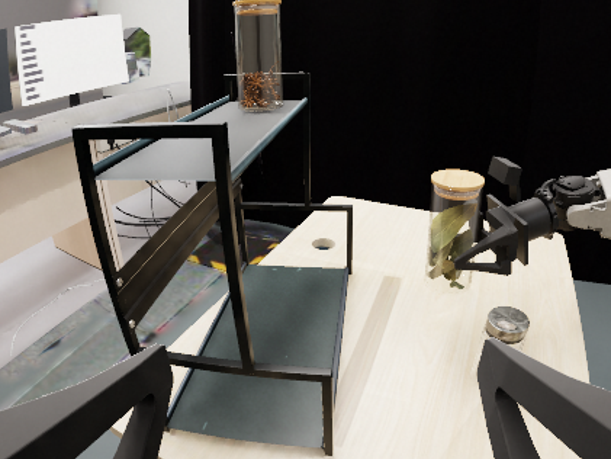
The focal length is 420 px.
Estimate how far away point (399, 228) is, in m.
0.94
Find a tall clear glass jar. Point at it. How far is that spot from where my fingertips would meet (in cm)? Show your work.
Where the fingertips would meet: at (323, 366), depth ~ 10.9 cm
Tall clear glass jar: at (453, 218), depth ~ 50.0 cm
Ahead = object depth - fingertip depth = 50.0 - 10.9 = 39.1 cm
Right of the fingertips ~ 14.0 cm
Down from the fingertips ~ -0.8 cm
Straight-line distance = sqrt(ahead**2 + right**2 + down**2) = sqrt(39.1**2 + 14.0**2 + (-0.8)**2) = 41.5 cm
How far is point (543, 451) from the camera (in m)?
0.39
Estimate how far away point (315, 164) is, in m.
1.91
